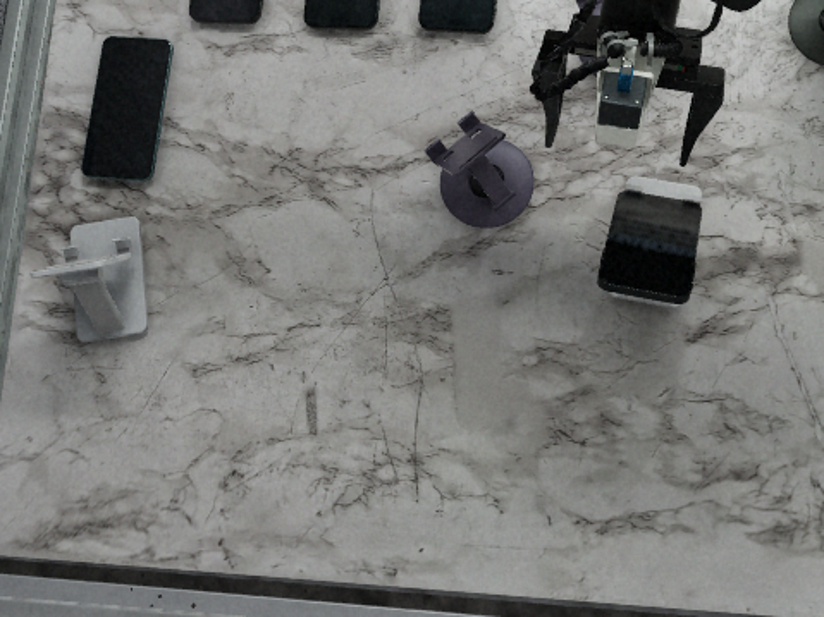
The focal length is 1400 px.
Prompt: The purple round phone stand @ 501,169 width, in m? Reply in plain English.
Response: Width-wise, the purple round phone stand @ 501,169 comes in at 0.08 meters.

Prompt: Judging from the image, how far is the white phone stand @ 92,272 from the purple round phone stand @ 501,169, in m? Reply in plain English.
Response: The distance from the white phone stand @ 92,272 to the purple round phone stand @ 501,169 is 0.37 meters.

